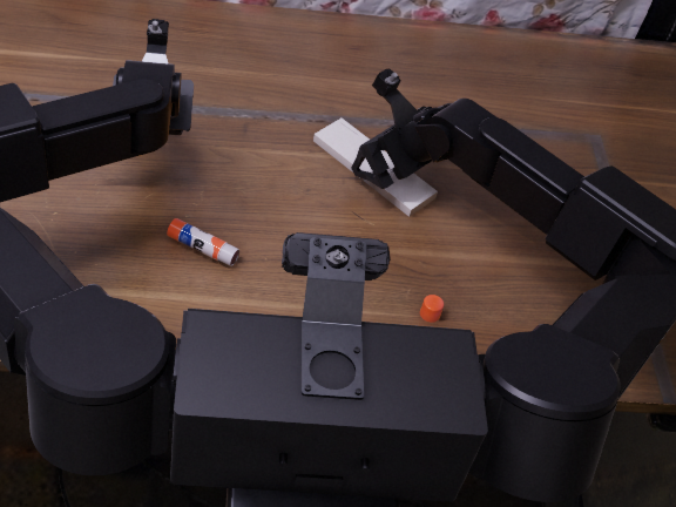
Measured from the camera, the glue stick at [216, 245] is 1.38 m away.
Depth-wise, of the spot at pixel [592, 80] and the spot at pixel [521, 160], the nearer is the spot at pixel [521, 160].
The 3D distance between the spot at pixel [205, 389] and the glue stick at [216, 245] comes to 0.52 m.
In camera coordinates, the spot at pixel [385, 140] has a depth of 1.42 m.
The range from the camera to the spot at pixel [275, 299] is 1.36 m.
